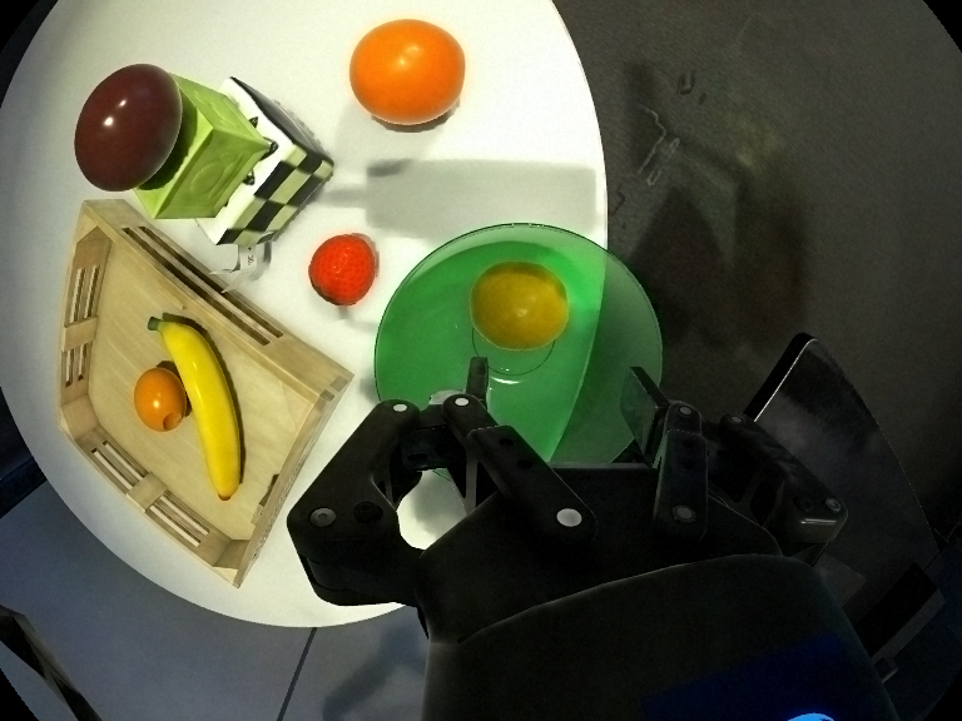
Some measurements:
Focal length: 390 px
Q1. Can you tell me whether the orange fruit at (153, 399) or the yellow lemon is closer to the camera?
A1. The yellow lemon.

Q2. Which has the lower depth value, the dark red plum or the red fruit at (348, 268)?
A2. The dark red plum.

Q3. In the real world, how wide is the yellow lemon?
A3. 2.3 in.

